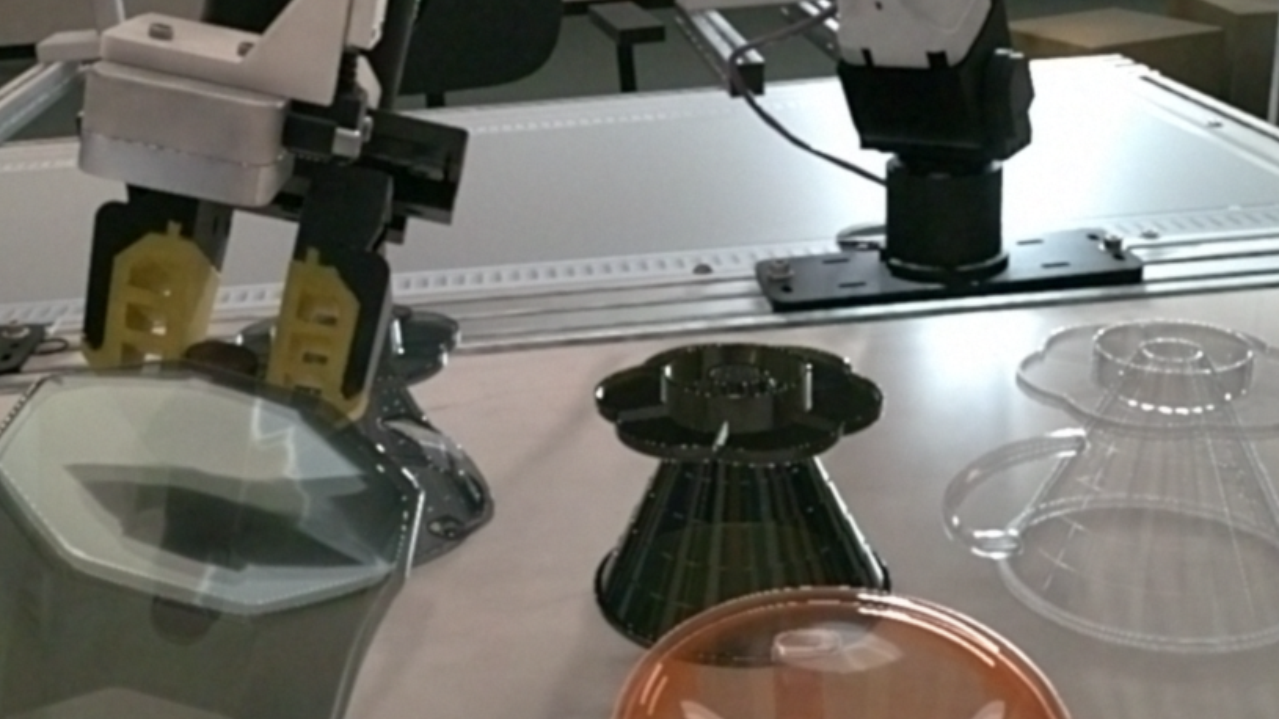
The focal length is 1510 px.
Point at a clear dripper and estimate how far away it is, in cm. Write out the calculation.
Location: (1169, 396)
Opposite edges: (1121, 323), (1121, 643)
Apparent size = 643 - 323 = 320 px
True size ~ 11.1 cm
Distance = focal length * true size / apparent size = 1510 * 11.1 / 320 = 52.4 cm
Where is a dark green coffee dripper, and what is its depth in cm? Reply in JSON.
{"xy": [710, 402], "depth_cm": 49.7}
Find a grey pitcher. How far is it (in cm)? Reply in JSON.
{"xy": [207, 554], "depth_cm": 29.2}
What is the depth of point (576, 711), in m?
0.485
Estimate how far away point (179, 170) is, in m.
0.321
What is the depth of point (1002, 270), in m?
0.814
